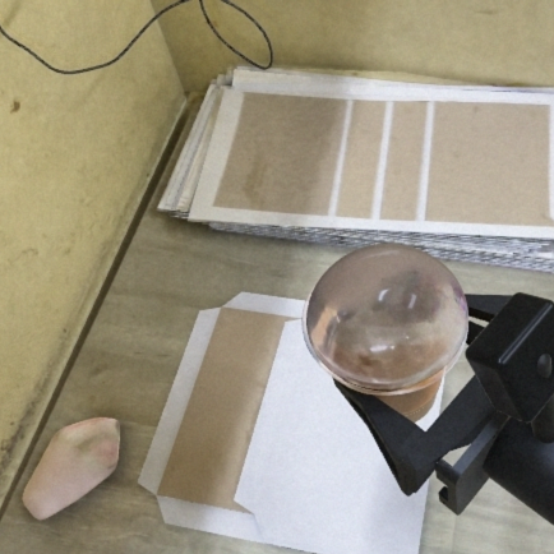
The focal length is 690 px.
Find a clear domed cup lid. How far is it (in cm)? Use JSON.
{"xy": [386, 321], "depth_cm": 33.4}
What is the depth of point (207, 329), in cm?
74.6
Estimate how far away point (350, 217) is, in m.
0.741
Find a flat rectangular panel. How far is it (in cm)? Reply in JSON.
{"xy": [372, 172], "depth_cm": 77.1}
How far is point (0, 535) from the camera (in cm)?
65.0
